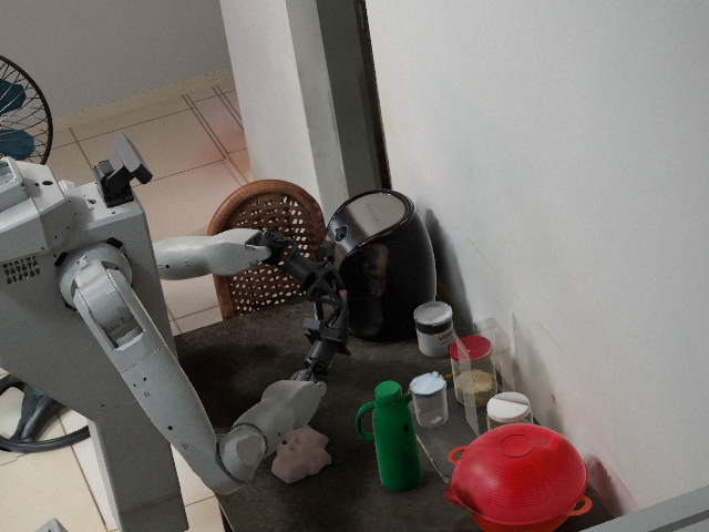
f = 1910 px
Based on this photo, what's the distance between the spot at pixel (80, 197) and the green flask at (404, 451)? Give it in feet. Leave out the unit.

3.0

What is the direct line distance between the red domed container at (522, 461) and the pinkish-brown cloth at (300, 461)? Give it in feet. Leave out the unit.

2.0

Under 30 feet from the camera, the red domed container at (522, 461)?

Yes.

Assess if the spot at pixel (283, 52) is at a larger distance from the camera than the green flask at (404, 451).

Yes.

